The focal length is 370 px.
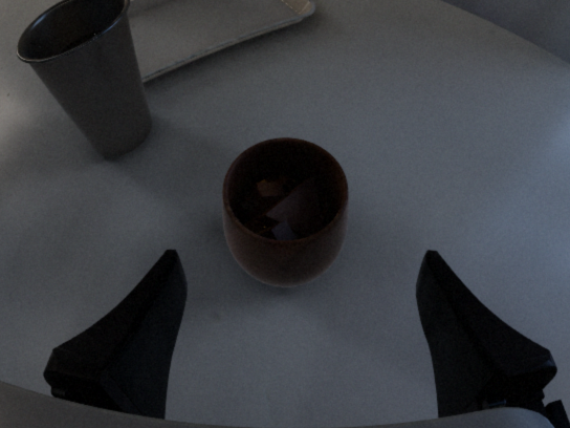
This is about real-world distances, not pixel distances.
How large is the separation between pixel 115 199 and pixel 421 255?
24.3 centimetres

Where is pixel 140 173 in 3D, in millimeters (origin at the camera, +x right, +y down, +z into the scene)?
(-121, -33, 291)

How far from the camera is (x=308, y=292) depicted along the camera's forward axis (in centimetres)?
24.6

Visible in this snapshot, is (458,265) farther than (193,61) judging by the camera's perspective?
No

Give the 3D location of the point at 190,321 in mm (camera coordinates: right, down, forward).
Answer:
(-64, 72, 236)

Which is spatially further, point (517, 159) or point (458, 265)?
point (517, 159)

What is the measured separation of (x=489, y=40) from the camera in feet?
1.28

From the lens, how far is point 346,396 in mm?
213

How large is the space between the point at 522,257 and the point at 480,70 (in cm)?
22.8

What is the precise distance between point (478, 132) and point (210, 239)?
262 mm

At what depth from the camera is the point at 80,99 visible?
0.737 ft

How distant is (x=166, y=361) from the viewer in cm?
12.8

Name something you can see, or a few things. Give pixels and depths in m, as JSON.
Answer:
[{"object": "white tray", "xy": [199, 14], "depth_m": 0.398}, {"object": "silver metal cup", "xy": [75, 27], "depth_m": 0.240}]

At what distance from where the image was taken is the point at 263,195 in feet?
0.68

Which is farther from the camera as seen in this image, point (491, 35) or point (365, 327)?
point (491, 35)

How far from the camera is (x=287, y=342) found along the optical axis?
0.23 meters

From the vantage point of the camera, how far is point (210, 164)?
295mm

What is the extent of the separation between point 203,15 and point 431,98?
0.28 m
